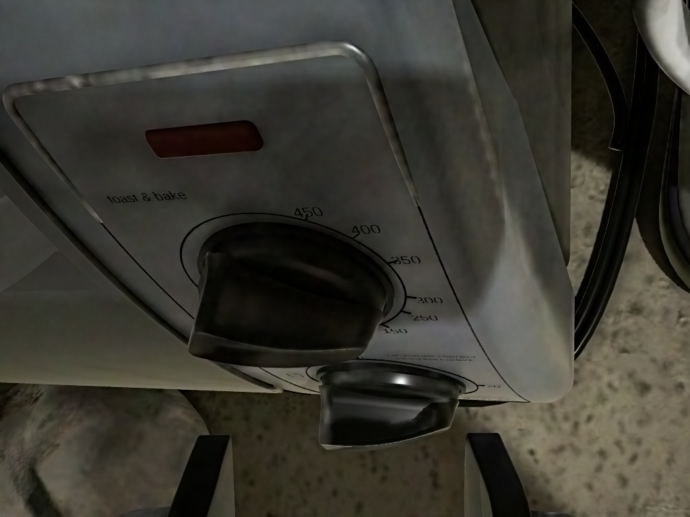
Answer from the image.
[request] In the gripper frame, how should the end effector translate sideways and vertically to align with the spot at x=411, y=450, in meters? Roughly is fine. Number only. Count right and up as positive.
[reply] [+0.02, -0.04]
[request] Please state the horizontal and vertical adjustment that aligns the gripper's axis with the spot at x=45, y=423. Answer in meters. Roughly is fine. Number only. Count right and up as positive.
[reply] [-0.11, -0.04]
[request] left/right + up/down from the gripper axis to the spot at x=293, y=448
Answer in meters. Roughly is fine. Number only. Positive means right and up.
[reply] [-0.02, -0.05]
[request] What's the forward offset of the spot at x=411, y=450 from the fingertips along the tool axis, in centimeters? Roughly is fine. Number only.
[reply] 9
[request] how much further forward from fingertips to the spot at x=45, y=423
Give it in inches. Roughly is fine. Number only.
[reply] 4
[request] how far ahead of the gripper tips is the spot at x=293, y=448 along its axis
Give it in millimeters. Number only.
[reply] 104
